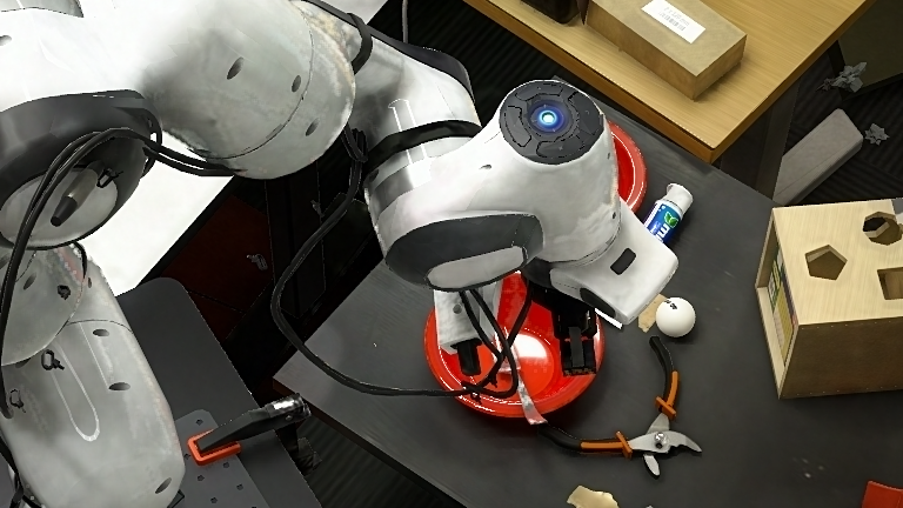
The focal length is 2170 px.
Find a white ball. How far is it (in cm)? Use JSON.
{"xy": [681, 322], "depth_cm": 219.1}
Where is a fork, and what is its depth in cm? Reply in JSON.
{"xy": [530, 412], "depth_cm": 209.1}
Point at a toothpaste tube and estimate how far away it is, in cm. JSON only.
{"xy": [656, 222], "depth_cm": 226.2}
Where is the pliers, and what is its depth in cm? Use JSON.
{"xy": [661, 434], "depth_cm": 213.8}
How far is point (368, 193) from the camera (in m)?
1.540
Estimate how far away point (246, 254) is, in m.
3.160
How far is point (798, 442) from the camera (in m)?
2.151
